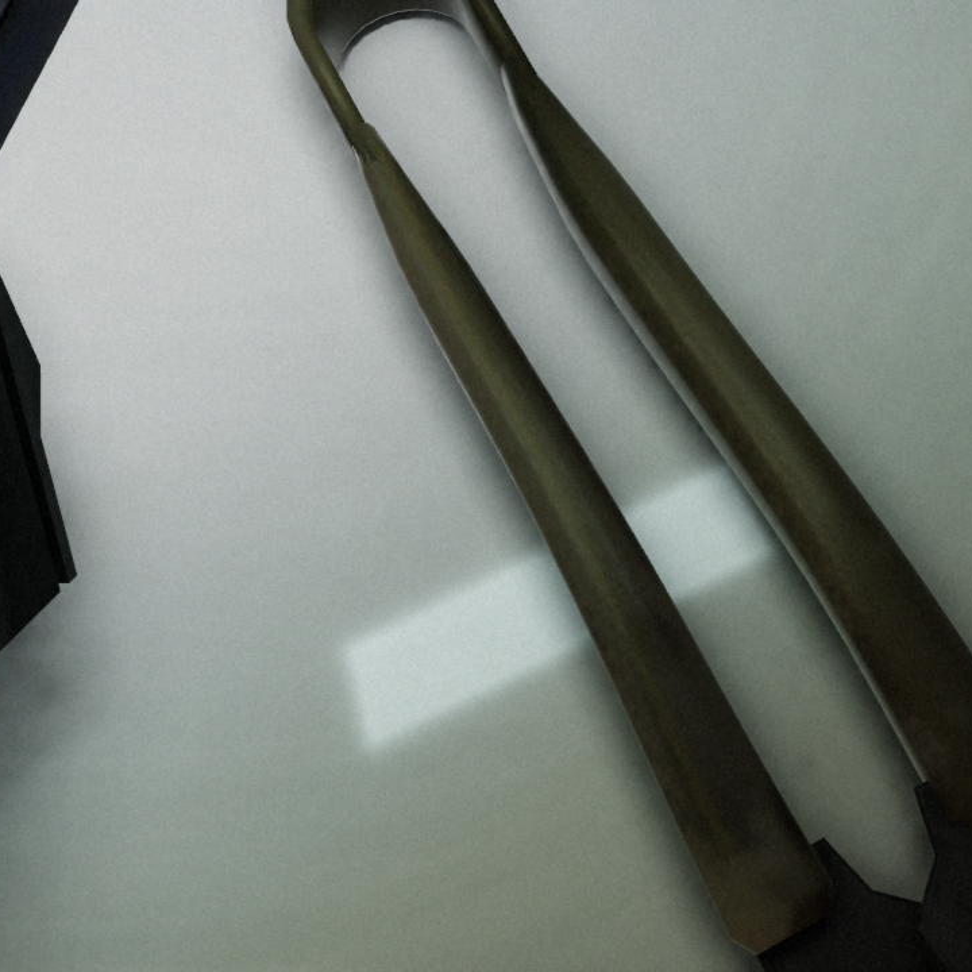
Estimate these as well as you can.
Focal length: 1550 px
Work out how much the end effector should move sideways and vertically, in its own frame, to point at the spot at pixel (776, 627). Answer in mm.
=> Move the gripper 9 mm to the right and 18 mm down.
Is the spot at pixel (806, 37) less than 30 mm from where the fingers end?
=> no
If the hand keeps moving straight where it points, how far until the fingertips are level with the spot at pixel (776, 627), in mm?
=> I'd say 8 mm.
